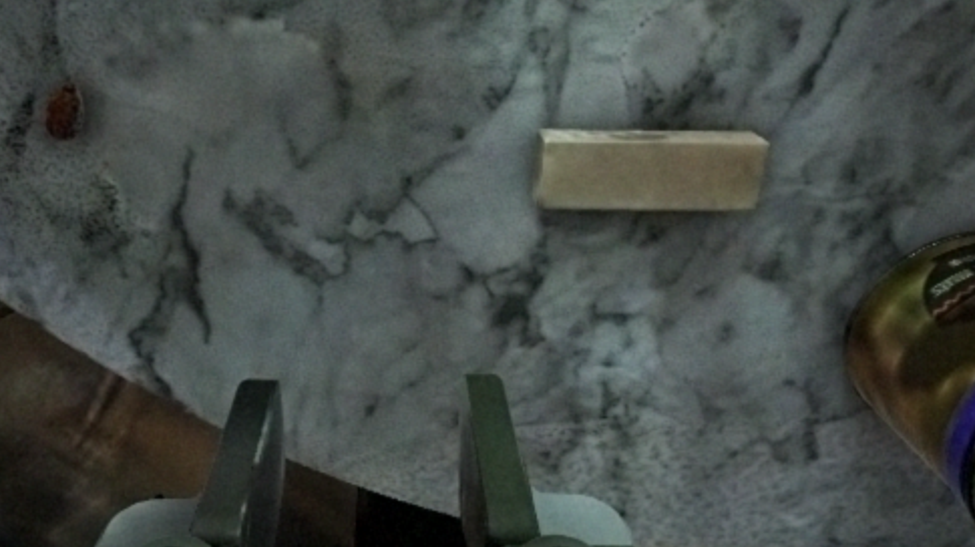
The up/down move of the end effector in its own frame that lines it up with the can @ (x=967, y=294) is 1.5 in down.
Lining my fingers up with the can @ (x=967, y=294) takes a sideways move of 7.8 in right.
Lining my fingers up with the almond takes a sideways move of 4.2 in left.
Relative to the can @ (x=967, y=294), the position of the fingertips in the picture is lower.
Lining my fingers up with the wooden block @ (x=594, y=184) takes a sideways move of 2.9 in right.
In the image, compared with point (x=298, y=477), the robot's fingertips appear higher.
